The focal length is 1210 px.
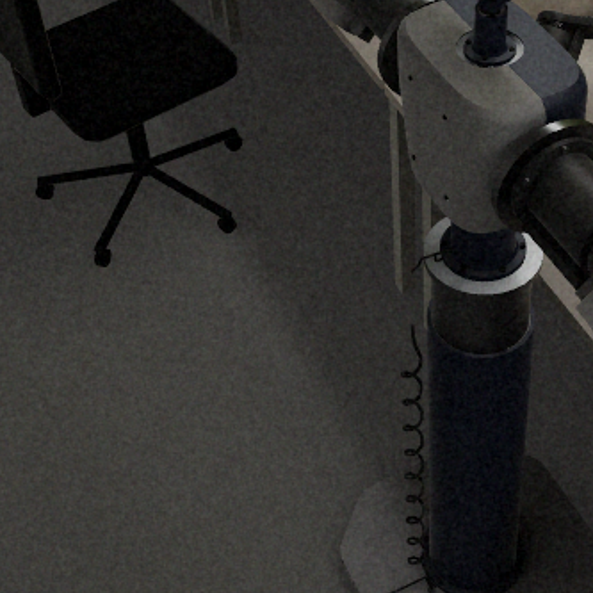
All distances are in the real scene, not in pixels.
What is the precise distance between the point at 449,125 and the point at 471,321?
0.42 meters

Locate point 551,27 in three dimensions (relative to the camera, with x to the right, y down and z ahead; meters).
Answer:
(0.441, -0.465, 2.048)

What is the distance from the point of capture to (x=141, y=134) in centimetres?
326.0

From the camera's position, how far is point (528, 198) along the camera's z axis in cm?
154.0

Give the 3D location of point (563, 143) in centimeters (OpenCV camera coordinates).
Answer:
(33.8, -19.3, 150.5)

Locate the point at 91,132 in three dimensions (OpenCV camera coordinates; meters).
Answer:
(-0.491, -0.393, 2.904)

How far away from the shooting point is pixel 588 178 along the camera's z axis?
1484mm

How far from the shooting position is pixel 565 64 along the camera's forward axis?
5.101 ft

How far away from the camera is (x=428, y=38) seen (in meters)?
1.62

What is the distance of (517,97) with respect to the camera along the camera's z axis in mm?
1517

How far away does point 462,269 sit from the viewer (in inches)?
72.37

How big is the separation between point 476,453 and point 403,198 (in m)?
0.89

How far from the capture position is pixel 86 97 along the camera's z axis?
296.1cm

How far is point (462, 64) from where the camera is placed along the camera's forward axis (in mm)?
1572

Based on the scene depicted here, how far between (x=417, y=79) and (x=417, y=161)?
158mm
